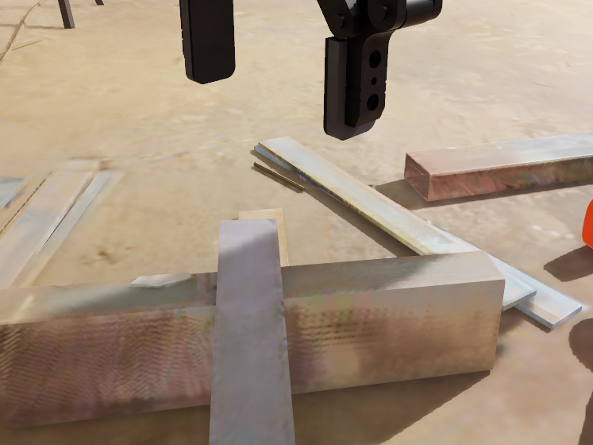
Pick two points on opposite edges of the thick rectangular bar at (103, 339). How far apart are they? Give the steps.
Real size ≈ 10.1 cm
Opposite edges: (99, 281), (110, 416)
Apparent size = sqrt((110 - 99)^2 + (416 - 281)^2) = 135 px
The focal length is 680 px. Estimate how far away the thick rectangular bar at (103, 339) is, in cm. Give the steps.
Depth = focal length * real size / apparent size = 680 * 10.1 / 135 = 50.9 cm
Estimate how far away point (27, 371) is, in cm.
47.9
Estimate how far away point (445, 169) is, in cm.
86.6
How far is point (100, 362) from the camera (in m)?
0.489
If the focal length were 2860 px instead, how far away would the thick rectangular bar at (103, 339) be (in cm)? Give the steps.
Depth = focal length * real size / apparent size = 2860 * 10.1 / 135 = 214.0 cm
